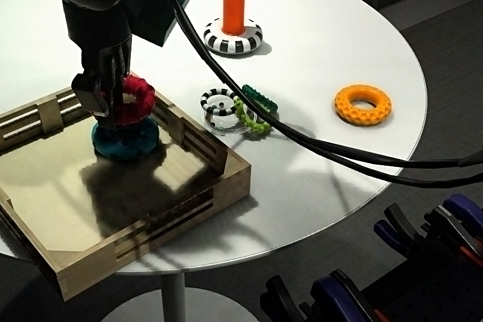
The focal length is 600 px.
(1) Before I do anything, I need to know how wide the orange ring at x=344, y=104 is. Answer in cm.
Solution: About 8.7 centimetres
